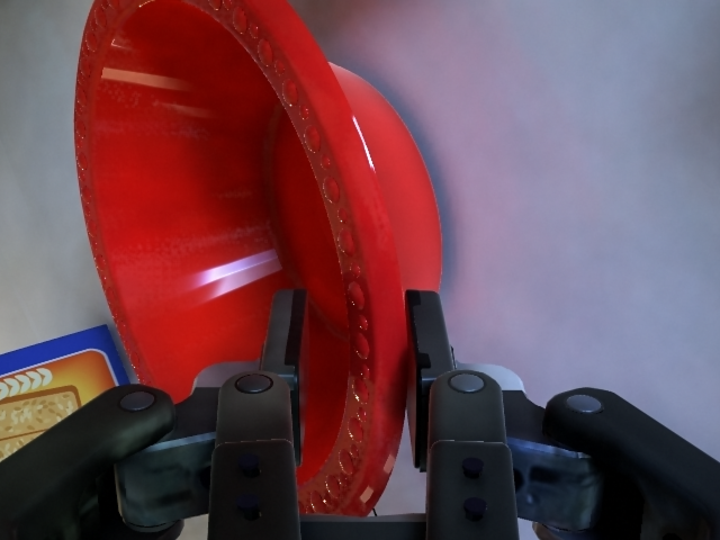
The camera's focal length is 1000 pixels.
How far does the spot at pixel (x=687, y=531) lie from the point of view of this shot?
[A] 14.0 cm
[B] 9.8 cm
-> A
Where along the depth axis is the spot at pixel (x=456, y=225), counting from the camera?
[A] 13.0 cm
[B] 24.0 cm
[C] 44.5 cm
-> B
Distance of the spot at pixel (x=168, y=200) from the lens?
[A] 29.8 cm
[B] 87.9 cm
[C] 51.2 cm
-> A
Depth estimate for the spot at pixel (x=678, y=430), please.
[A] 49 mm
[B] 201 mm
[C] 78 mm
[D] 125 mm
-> B
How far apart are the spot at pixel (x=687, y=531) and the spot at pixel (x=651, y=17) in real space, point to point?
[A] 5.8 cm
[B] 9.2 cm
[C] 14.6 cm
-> B
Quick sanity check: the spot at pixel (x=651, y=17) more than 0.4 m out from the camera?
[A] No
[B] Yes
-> A
